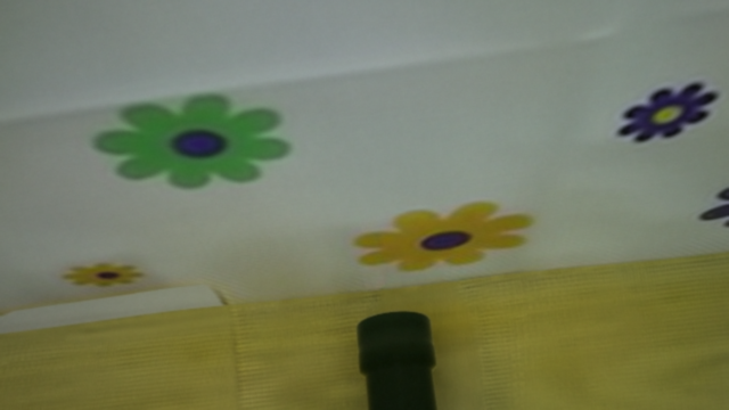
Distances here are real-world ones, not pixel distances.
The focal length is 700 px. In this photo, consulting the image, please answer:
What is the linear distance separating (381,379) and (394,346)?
0.046ft

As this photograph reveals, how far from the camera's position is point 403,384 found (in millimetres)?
273

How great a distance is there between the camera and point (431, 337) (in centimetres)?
29.0

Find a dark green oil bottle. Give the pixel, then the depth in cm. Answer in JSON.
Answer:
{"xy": [383, 358], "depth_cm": 27.7}

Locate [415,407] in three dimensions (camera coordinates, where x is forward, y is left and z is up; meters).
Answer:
(0.270, -0.019, -0.078)

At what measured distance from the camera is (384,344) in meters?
0.28

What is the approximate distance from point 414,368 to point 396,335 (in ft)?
0.05

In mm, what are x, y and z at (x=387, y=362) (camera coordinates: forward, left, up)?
(276, -9, -62)

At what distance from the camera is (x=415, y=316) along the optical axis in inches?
11.28

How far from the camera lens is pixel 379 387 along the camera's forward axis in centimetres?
27.6

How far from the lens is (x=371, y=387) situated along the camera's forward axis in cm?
27.9

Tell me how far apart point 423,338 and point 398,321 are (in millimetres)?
12

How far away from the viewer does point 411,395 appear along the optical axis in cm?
27.2

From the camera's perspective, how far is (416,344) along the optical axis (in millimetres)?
280

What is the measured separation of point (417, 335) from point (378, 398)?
2.9cm
